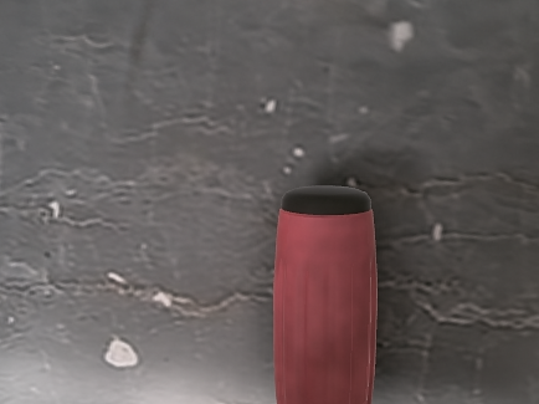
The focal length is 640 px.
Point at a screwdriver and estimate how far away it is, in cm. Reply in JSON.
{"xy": [307, 307], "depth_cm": 12.9}
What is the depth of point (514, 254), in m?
0.152
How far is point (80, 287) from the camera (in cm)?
15.1
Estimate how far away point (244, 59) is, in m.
0.143
